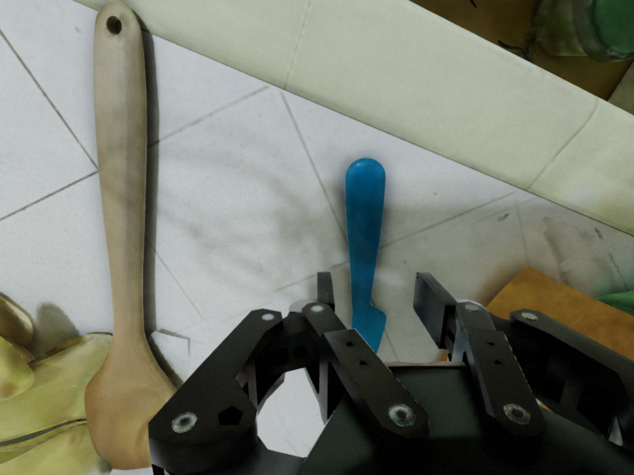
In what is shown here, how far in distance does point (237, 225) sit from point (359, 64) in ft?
0.357

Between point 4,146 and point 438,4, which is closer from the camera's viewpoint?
point 4,146

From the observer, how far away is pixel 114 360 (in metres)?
0.205

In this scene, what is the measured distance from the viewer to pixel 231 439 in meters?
0.069

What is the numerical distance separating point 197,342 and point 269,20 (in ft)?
0.651

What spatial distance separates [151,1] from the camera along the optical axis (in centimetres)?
14.4

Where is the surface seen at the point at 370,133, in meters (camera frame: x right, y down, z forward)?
(0.029, -0.057, 0.173)

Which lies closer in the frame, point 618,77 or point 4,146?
point 4,146

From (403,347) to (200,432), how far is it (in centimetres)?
18.8

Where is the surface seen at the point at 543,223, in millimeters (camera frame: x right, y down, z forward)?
(142, -9, 199)

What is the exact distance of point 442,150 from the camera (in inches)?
6.95

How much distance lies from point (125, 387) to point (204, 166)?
0.162 m

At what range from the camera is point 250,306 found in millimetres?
212

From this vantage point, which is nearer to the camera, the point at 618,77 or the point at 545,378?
the point at 545,378

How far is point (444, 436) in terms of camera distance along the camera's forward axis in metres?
0.071

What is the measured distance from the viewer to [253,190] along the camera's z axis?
182mm

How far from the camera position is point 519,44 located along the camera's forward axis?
38.30 inches
